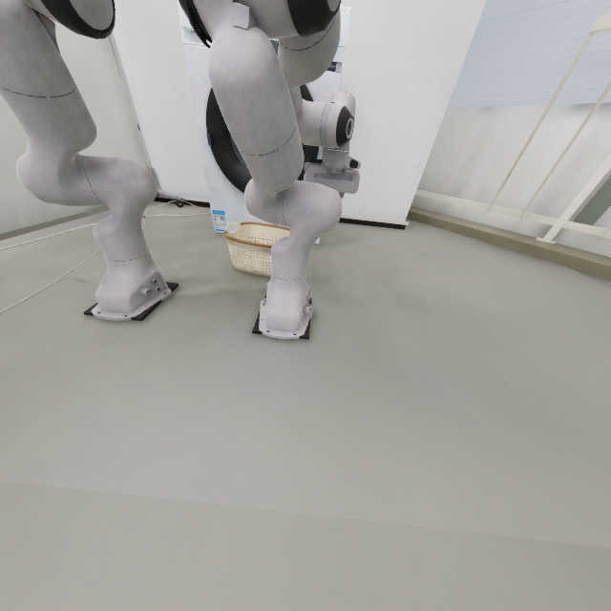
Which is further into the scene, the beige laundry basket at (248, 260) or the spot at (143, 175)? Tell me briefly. Farther: the beige laundry basket at (248, 260)
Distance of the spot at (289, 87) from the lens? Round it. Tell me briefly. Estimated at 0.45 m.
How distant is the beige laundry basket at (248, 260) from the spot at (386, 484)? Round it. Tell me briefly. Looks like 0.79 m.
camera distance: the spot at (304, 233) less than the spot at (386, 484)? No
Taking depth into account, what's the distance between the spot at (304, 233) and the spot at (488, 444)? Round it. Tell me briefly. The distance is about 0.61 m.
